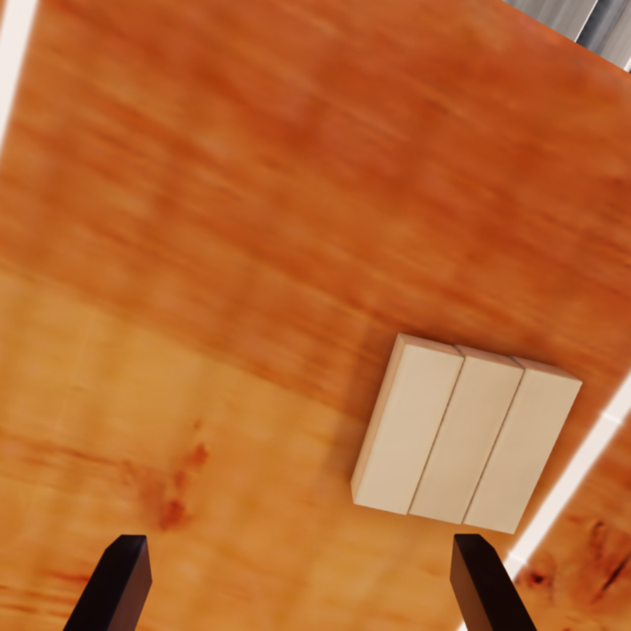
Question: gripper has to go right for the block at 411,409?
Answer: Yes

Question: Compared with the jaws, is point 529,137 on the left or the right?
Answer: Right

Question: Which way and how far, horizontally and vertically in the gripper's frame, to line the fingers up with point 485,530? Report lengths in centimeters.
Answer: Right by 8.6 cm; down by 5.5 cm

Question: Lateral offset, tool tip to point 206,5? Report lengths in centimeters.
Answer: Left by 3.3 cm

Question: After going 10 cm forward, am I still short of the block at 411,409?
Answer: No

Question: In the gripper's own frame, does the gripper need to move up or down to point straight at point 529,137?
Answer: Up

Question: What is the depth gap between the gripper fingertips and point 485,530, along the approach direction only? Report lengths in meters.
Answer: Roughly 0.071 m

